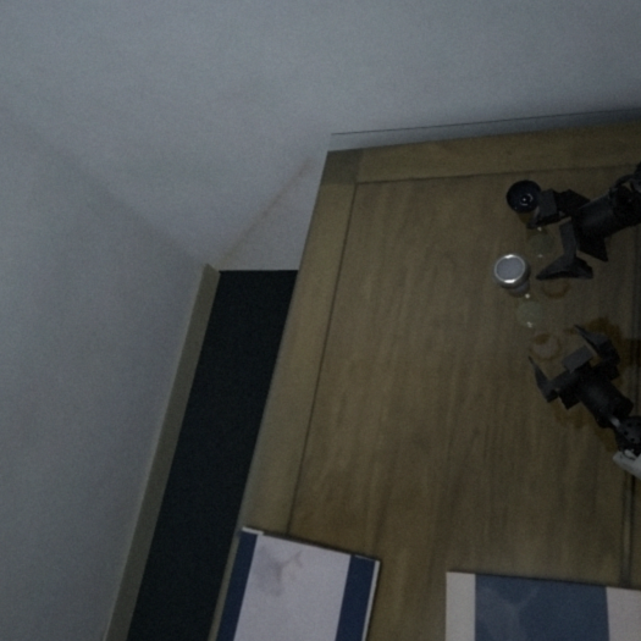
farther-by the spot at (302, 561) vs the spot at (598, 639) ... 0.8 ft.
closer one (the spot at (280, 575), the spot at (581, 399)) ... The spot at (581, 399).
greater camera distance (the spot at (631, 214), the glass container located at (521, 307)) ... The glass container located at (521, 307).
viewer distance to the spot at (623, 598) ... 3.7 ft.
distance between the spot at (598, 639) and the glass container located at (521, 307) ... 1.8 ft.
the spot at (239, 556) camera range ... 4.6 ft.
